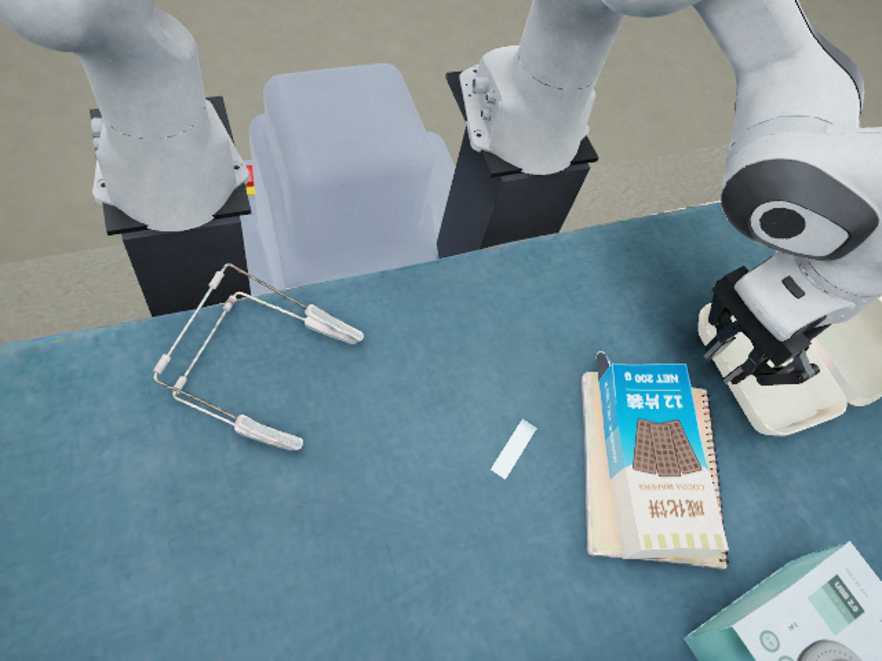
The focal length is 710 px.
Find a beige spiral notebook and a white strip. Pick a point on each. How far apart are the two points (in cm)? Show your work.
Beige spiral notebook: pixel (602, 519), depth ~ 76.4 cm
White strip: pixel (518, 442), depth ~ 80.0 cm
Difference in the image plane ~ 11.6 cm
Depth difference = 80.0 - 76.4 = 3.6 cm
Total distance = sqrt(difference in the image plane**2 + depth difference**2) = sqrt(11.6**2 + 3.6**2) = 12.1 cm
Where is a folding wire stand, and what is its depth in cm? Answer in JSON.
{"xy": [255, 433], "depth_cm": 72.4}
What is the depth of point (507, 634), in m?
0.699
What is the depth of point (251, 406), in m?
0.772
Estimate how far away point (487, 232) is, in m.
1.095
